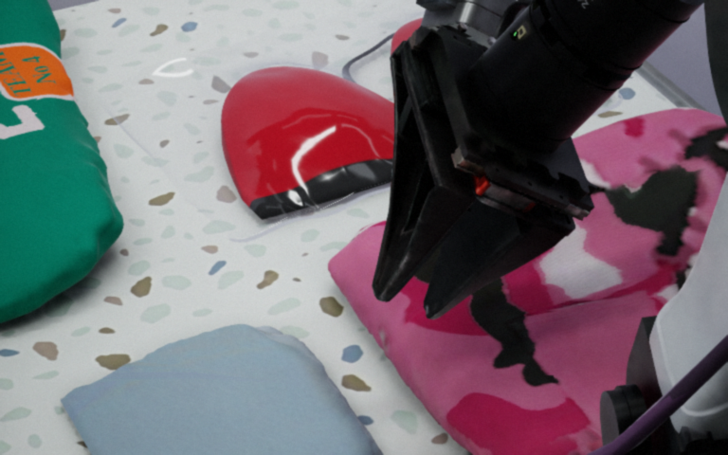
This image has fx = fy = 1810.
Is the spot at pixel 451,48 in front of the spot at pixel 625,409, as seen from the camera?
No
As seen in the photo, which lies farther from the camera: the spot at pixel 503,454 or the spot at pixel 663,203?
The spot at pixel 663,203 lies farther out.
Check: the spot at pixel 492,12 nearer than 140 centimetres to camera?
Yes
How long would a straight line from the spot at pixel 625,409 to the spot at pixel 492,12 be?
Around 25.6 centimetres.
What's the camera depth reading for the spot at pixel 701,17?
Roughly 126.4 centimetres from the viewpoint.
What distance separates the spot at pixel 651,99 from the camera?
Looks like 121.6 centimetres.
